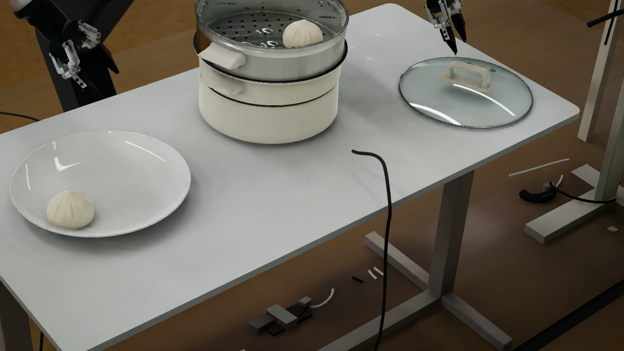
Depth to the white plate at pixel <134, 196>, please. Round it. 6 feet
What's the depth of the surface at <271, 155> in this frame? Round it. 6 feet
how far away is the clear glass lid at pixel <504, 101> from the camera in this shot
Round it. 7 feet
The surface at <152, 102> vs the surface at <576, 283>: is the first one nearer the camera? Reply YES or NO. YES
